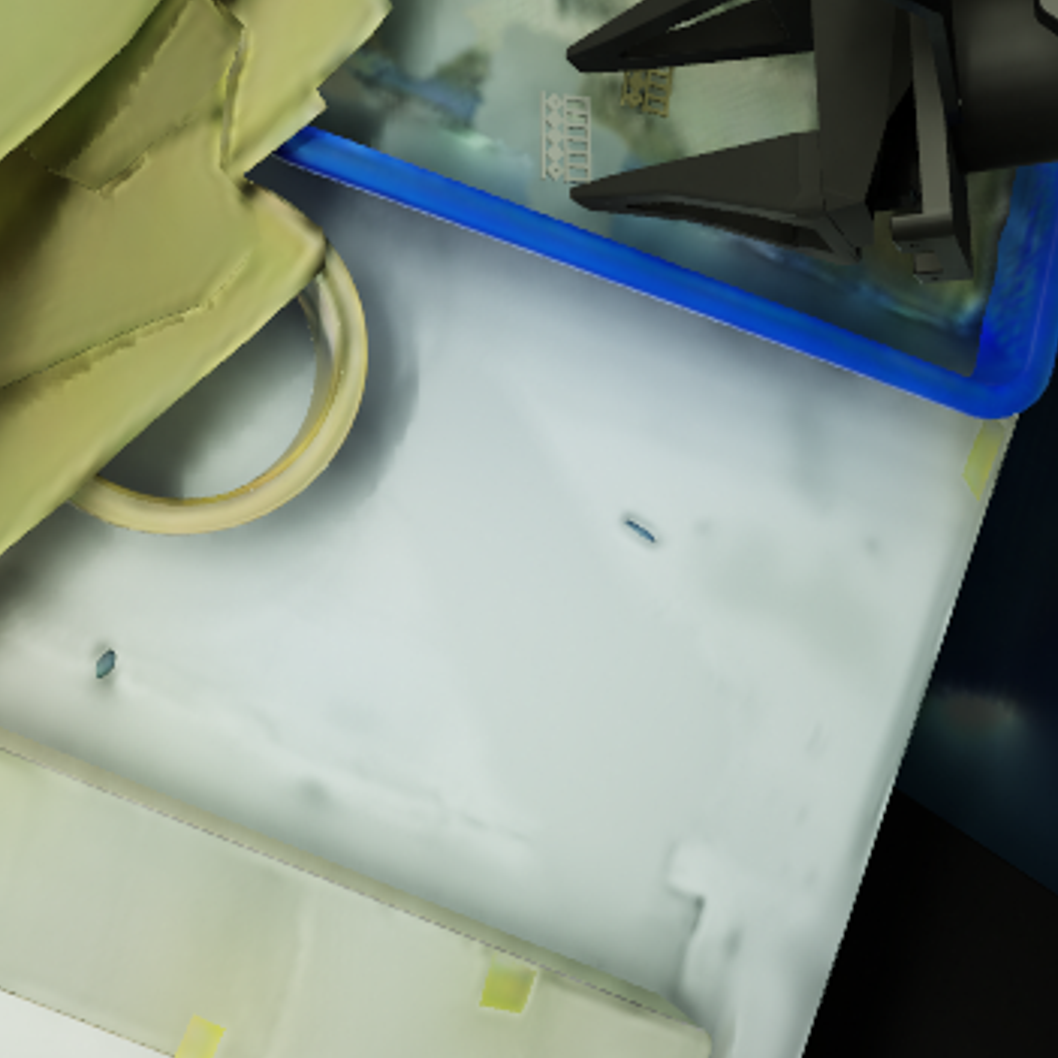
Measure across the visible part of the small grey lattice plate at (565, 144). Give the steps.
Physical size ≈ 2.8 cm
Edge pixels: (565, 93), (565, 183)
Size in the image = 183 − 93 = 90 px
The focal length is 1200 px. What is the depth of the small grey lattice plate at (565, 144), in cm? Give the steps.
Distance = focal length × physical size / size in the image = 1200 × 2.8 / 90 = 37.3 cm
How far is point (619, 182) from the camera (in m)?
0.330
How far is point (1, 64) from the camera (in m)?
0.274
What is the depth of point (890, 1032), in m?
0.866
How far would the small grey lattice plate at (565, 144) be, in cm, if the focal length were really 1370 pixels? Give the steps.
Distance = focal length × physical size / size in the image = 1370 × 2.8 / 90 = 42.6 cm
